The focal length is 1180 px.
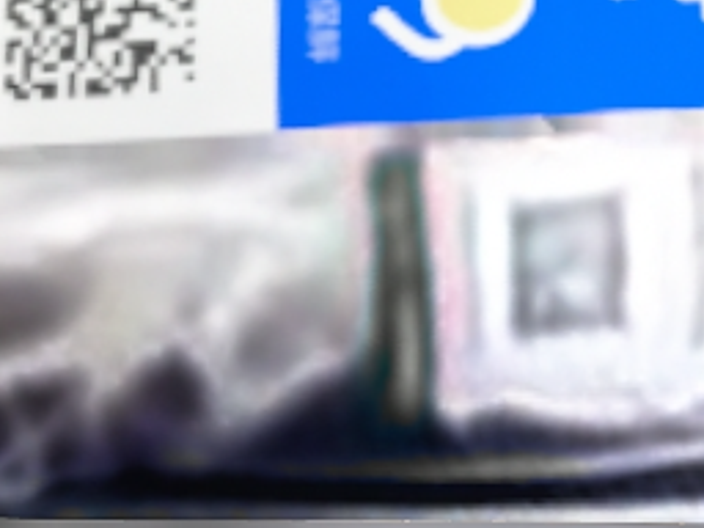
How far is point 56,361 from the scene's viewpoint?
0.370 ft

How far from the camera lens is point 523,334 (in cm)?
10.6

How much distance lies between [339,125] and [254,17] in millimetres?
13

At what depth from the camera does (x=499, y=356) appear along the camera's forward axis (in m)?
0.107

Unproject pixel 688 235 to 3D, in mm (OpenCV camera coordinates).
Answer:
(30, -3, 104)

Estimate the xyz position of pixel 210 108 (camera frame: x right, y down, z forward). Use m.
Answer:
(-0.013, -0.014, 0.111)

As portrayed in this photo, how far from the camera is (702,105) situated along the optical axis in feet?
0.343

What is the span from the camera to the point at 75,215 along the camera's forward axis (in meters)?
0.112

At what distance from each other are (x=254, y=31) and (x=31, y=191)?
2.5cm

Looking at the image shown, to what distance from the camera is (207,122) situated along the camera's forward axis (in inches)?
4.35

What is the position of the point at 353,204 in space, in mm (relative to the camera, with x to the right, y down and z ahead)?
(0, -5, 108)

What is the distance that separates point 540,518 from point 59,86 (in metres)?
0.060

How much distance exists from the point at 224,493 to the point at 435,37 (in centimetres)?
4.7

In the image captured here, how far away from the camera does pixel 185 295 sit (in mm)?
110

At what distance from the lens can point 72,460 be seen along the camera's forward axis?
115 mm

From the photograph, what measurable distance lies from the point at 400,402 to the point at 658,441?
2.5 cm

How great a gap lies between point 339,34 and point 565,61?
2.1 centimetres

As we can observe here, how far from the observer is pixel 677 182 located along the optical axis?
104mm
